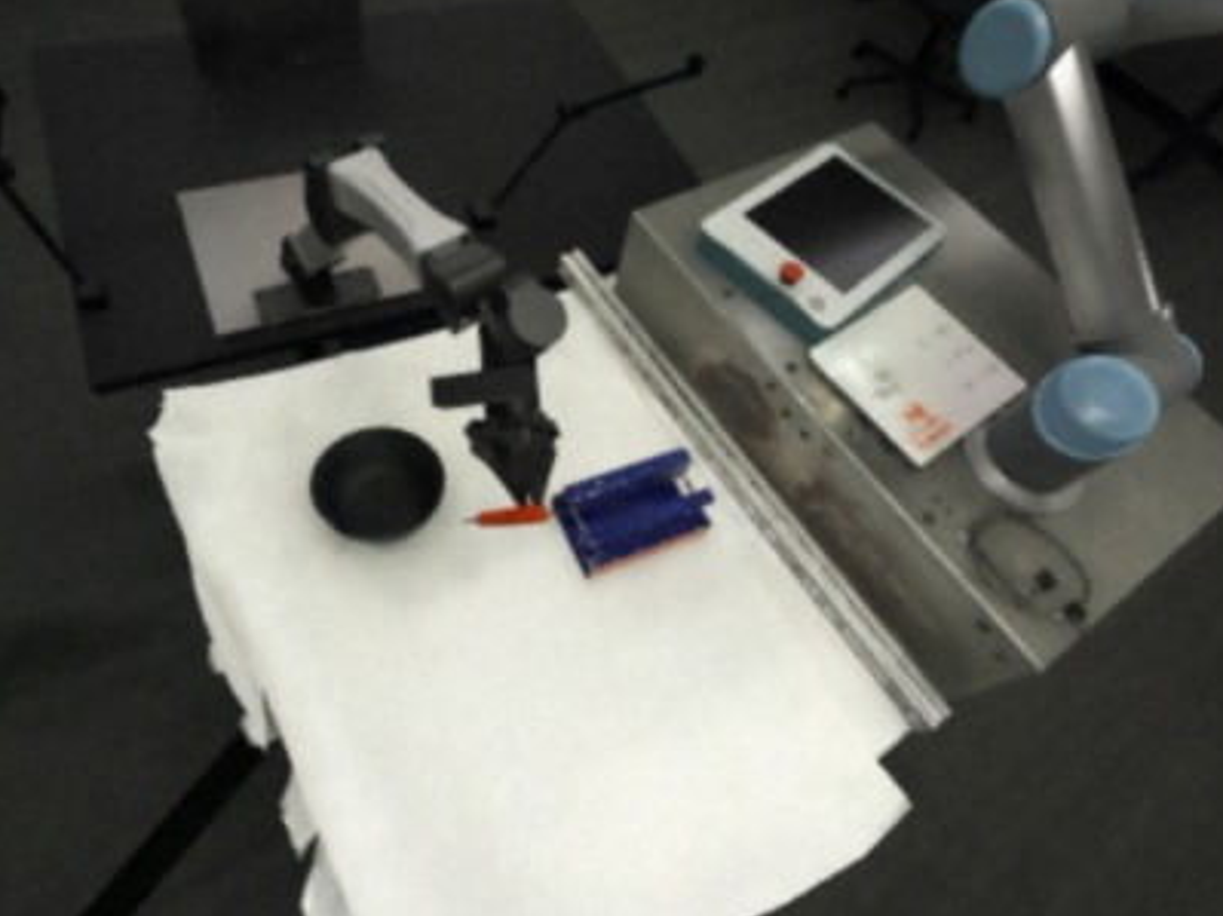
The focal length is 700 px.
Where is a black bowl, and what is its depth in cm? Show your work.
Location: (357, 494)
Edges: (309, 485), (443, 485)
Apparent size = 443 - 309 = 134 px
Physical size ≈ 17.1 cm
Distance from the camera = focal length · physical size / apparent size = 700 · 17.1 / 134 = 89.3 cm
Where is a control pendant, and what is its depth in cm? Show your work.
Location: (850, 246)
Edges: (757, 187), (885, 293)
Apparent size = √((885 - 757)² + (293 - 187)²) = 166 px
Physical size ≈ 24.1 cm
Distance from the camera = focal length · physical size / apparent size = 700 · 24.1 / 166 = 101.6 cm
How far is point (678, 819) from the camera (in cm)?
82.4
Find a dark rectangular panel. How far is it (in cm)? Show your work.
Location: (277, 10)
Edges: (183, 19), (361, 6)
Apparent size = √((361 - 183)² + (19 - 6)²) = 178 px
Physical size ≈ 32.7 cm
Distance from the camera = focal length · physical size / apparent size = 700 · 32.7 / 178 = 128.6 cm
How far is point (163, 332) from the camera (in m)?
1.121
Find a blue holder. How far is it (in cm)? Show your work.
Location: (663, 516)
Edges: (620, 469), (652, 553)
Apparent size = √((652 - 620)² + (553 - 469)²) = 90 px
Physical size ≈ 12.3 cm
Distance from the camera = focal length · physical size / apparent size = 700 · 12.3 / 90 = 95.7 cm
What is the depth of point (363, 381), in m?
1.055
